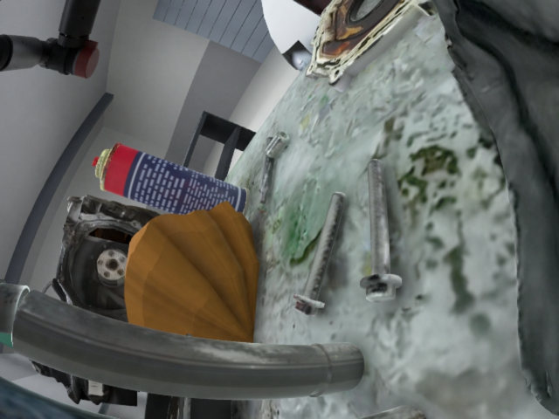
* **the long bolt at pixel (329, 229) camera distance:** 14cm
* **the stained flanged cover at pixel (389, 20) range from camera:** 14cm
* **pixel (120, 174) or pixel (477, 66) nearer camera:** pixel (477, 66)
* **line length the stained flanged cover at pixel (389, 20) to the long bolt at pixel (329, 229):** 14cm
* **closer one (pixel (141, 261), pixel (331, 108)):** pixel (141, 261)
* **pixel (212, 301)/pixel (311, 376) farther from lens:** pixel (212, 301)
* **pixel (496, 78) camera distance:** 7cm
